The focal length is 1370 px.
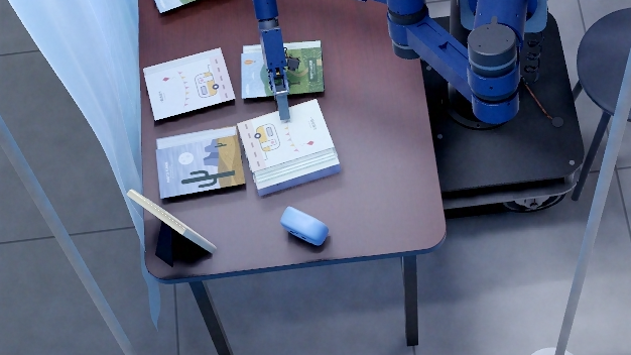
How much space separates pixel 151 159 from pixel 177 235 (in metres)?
0.191

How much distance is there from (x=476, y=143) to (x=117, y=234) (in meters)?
1.022

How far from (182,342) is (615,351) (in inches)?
43.22

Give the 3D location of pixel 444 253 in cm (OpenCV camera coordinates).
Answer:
(33.7, 19.9, 357.8)

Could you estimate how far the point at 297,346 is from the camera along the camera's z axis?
3.493 m

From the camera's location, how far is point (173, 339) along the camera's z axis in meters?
3.526

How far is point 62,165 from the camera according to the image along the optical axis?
3.780m

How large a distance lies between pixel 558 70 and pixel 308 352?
0.948 metres

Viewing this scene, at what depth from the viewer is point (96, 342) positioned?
353.8 cm

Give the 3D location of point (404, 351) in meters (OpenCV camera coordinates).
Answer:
(0.226, 0.441, 3.466)

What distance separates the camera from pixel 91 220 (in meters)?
3.698

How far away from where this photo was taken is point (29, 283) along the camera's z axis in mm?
3627

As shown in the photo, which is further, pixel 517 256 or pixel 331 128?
pixel 517 256

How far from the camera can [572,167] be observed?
324.8cm

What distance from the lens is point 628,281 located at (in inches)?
138.00

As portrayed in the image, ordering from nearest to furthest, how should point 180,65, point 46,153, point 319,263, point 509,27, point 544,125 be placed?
point 509,27 < point 319,263 < point 180,65 < point 544,125 < point 46,153
